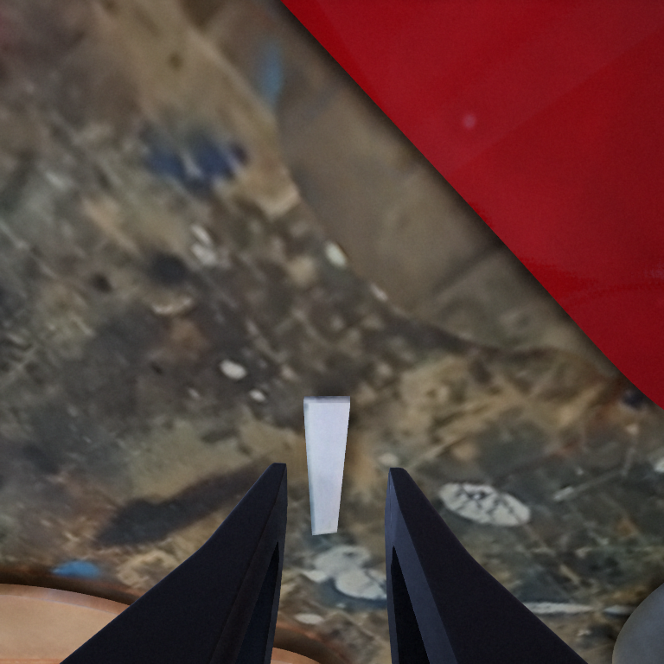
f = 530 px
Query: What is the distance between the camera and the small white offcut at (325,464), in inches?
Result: about 4 inches
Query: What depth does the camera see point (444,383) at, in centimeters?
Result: about 11 centimeters
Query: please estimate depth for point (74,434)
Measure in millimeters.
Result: about 114 millimeters
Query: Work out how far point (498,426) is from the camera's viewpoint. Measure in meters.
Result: about 0.11 meters
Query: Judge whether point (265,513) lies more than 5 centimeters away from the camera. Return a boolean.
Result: true
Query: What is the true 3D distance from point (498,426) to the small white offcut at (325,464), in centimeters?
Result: about 4 centimeters
